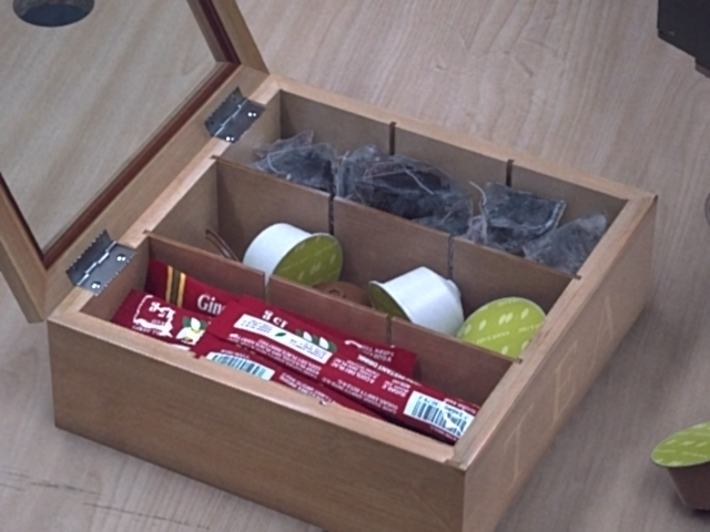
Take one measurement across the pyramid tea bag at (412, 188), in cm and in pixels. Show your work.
Physical size ≈ 5.3 cm
Endpoints: (365, 173), (461, 205)
Apparent size = √((461 - 365)² + (205 - 173)²) = 101 px
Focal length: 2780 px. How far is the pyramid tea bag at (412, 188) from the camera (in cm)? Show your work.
Depth = focal length · physical size / apparent size = 2780 · 5.3 / 101 = 145.9 cm
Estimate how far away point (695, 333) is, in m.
1.468
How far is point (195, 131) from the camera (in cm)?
146.6
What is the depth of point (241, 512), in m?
1.366
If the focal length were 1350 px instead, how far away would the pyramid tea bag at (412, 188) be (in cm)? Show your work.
Depth = focal length · physical size / apparent size = 1350 · 5.3 / 101 = 70.8 cm
